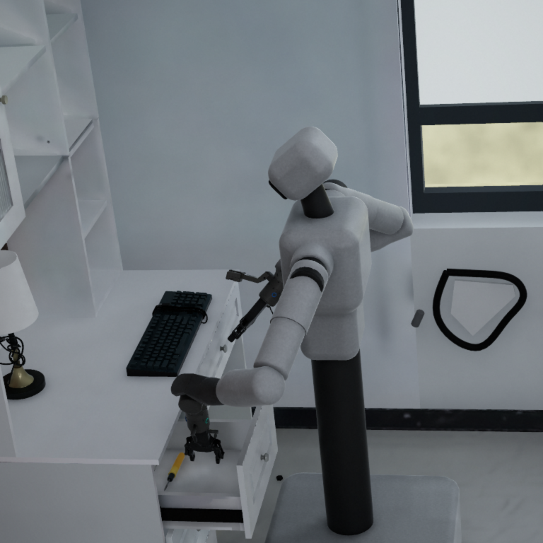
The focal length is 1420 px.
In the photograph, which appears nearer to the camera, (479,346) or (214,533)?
(214,533)

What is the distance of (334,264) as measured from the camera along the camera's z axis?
3.439m

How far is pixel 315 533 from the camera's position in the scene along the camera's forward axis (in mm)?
3919

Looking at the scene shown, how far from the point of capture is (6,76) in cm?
353.3

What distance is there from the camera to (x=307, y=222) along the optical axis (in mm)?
3487

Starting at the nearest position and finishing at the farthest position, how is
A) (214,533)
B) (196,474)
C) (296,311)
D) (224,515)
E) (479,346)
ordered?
(296,311)
(224,515)
(196,474)
(214,533)
(479,346)

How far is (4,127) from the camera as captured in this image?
3.401m

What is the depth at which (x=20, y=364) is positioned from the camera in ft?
12.304

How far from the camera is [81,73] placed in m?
4.089

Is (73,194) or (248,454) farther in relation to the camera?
(73,194)

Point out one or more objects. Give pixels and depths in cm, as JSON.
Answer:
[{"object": "table lamp", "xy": [16, 290], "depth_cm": 362.0}, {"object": "black keyboard", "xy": [177, 310], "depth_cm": 403.9}]

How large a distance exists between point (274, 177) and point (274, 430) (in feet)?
2.447

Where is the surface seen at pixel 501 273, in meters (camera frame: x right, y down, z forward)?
(0.722, 0.008, 4.459)

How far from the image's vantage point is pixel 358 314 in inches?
141.73

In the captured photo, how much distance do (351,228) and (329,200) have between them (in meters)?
0.106

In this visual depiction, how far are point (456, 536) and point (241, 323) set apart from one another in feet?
2.763

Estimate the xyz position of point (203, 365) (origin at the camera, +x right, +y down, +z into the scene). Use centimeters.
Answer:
(-18.6, 25.7, 387.4)

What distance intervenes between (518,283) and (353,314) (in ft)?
3.496
